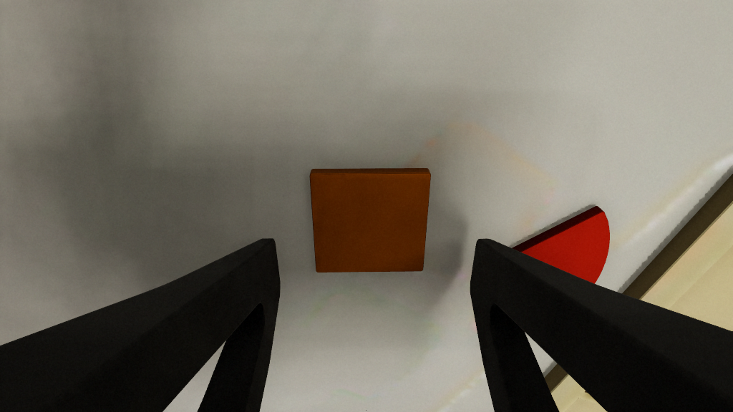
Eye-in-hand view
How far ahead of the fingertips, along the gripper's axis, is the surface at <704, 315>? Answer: 0.006 m
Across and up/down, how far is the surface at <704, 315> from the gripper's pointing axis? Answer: 0.086 m right; 0.022 m down
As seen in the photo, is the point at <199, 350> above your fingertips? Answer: no
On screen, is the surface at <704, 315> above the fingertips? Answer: no
